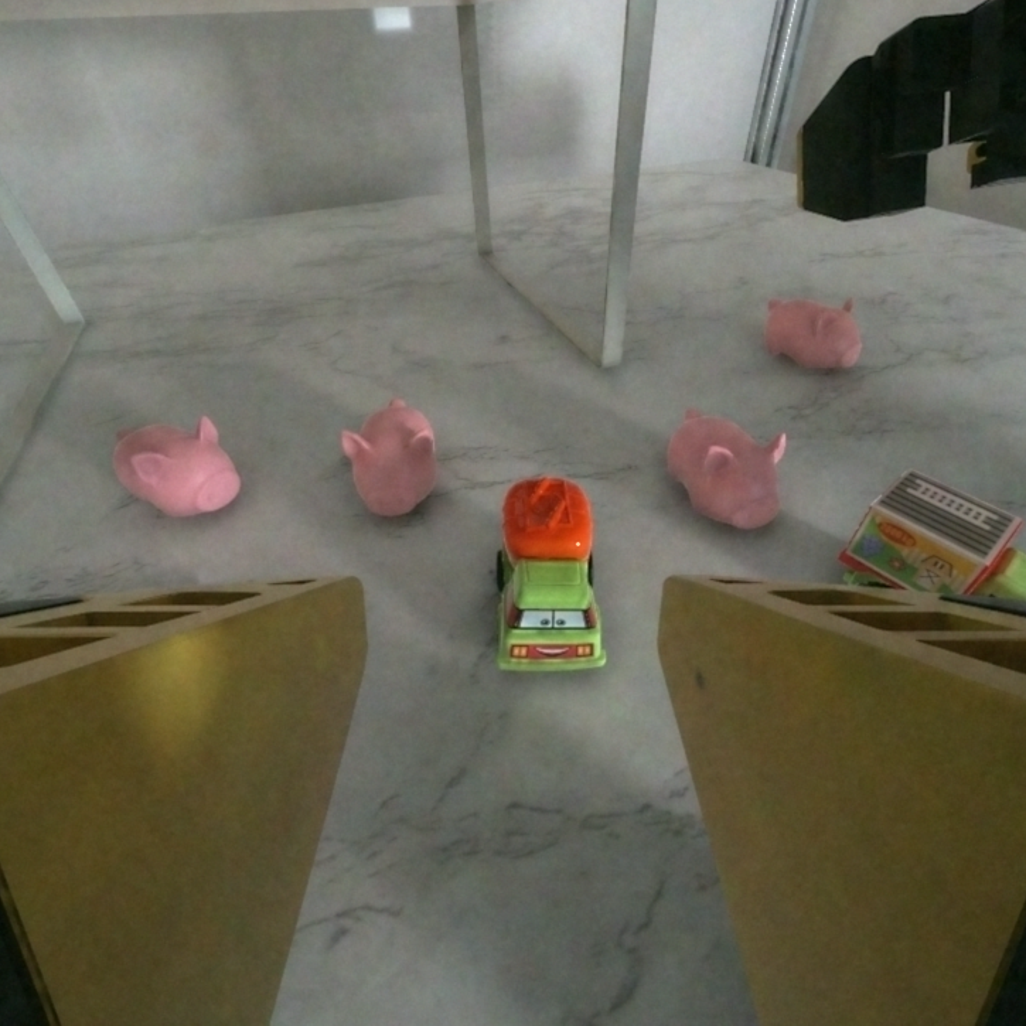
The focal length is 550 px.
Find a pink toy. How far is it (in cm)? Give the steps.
Pixel: (208, 473)
Edge pixels: (169, 426), (183, 516)
Apparent size = √((183 - 169)² + (516 - 426)²) = 91 px
Real size ≈ 3.6 cm
Distance from the camera = focal length · real size / apparent size = 550 · 3.6 / 91 = 21.8 cm
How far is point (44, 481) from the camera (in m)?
0.229
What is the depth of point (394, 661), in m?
0.159
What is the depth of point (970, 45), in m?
0.201
